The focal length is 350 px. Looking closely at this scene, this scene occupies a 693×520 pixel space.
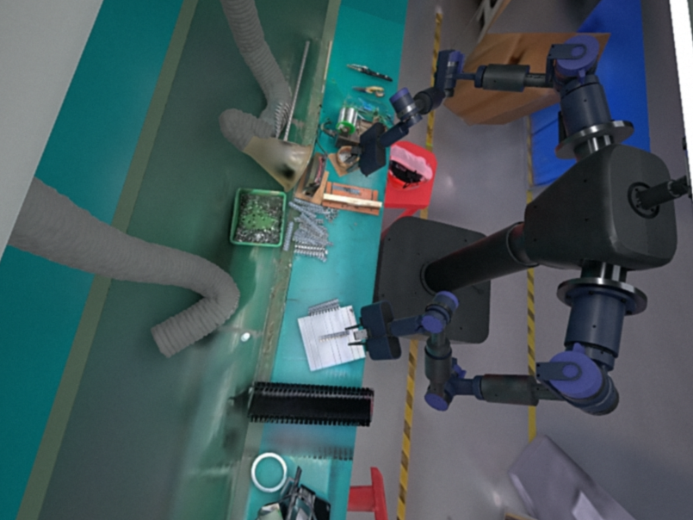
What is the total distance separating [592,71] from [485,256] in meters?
0.598

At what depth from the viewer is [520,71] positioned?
3.757 feet

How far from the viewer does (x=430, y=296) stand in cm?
170.9

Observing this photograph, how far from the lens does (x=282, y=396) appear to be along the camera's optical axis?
1.071 metres

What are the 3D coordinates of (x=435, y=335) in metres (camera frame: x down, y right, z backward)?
(0.195, 0.227, -0.918)

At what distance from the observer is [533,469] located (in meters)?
1.997

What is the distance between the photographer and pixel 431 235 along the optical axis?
1.791 m

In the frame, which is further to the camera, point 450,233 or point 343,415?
point 450,233

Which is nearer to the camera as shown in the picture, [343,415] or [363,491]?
[343,415]

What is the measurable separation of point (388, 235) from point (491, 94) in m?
1.286

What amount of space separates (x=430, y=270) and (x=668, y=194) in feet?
3.072

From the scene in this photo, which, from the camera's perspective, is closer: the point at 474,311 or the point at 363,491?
the point at 363,491

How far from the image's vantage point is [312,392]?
1.094 metres

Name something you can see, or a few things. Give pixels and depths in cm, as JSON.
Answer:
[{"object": "black comb rack", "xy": [323, 406], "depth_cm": 109.9}]

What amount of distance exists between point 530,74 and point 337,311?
97.4 cm

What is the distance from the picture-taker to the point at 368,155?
46.92 inches

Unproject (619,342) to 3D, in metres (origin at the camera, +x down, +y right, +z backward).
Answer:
(0.184, 0.608, -0.819)

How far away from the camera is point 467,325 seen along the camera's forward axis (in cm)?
172.3
